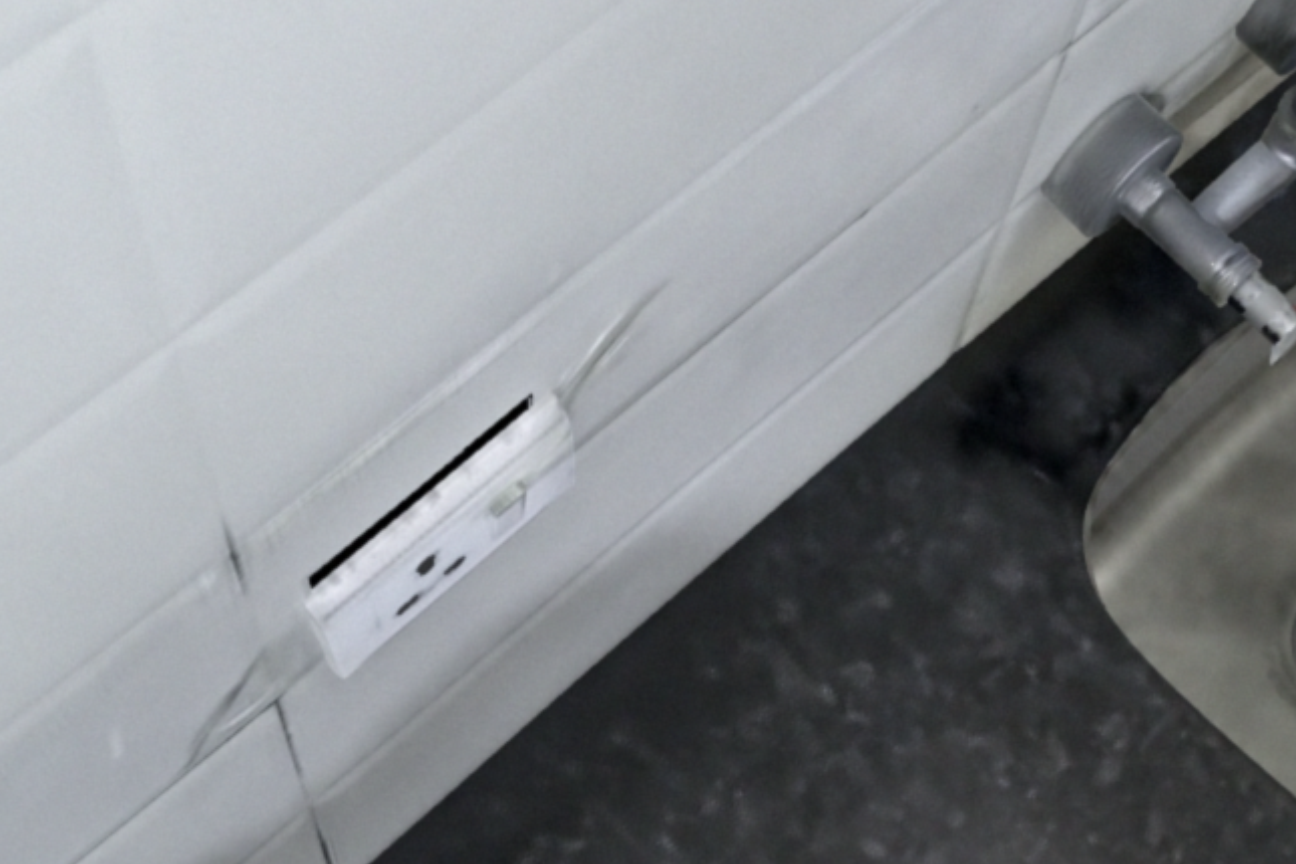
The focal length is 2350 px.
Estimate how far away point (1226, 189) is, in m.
1.20
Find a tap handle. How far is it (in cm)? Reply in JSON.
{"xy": [1274, 316], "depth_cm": 117.4}
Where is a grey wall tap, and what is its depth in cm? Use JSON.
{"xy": [1092, 203], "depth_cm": 118.2}
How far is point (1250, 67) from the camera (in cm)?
134.1
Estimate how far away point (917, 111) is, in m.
0.96
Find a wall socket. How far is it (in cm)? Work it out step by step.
Position in the image: (368, 593)
Edge pixels: (319, 641), (572, 430)
Span in the image = sqrt((572 - 319)^2 + (641 - 430)^2) = 329 px
Actual span ≈ 12.3 cm
Distance = focal length * actual span / span in the image = 2350 * 12.3 / 329 = 87.9 cm
